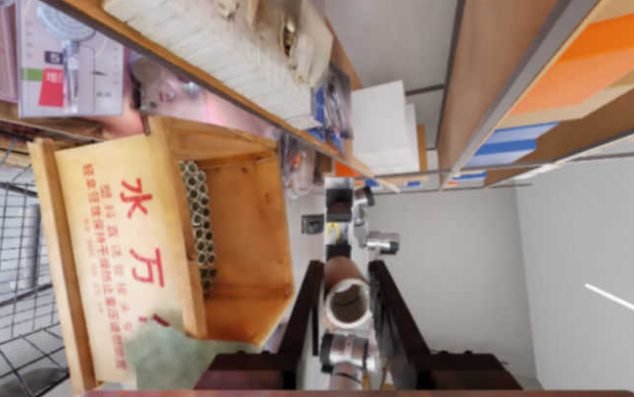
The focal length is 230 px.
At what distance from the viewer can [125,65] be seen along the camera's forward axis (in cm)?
66.3

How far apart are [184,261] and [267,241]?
12.10 inches

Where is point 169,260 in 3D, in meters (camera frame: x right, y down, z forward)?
(-0.205, 0.085, 0.349)

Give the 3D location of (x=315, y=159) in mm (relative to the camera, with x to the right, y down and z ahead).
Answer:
(2, -296, 1649)

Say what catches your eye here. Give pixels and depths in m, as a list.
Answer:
- pipe fitting (347,308): 0.158 m
- white box (151,18): 0.251 m

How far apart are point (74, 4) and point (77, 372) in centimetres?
51.3

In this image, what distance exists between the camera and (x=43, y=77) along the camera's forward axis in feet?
1.67

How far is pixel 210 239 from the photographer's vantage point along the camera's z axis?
2.152ft

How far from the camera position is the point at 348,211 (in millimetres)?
254

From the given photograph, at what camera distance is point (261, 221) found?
62.2cm

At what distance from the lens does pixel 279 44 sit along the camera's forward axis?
14.74 inches

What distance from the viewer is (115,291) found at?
15.42 inches

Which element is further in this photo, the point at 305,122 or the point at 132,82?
the point at 132,82

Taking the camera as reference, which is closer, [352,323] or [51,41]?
[352,323]

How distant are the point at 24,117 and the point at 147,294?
46.4 centimetres

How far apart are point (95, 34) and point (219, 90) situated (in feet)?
1.30

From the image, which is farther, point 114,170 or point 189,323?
point 114,170

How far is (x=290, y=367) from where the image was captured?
0.233 ft
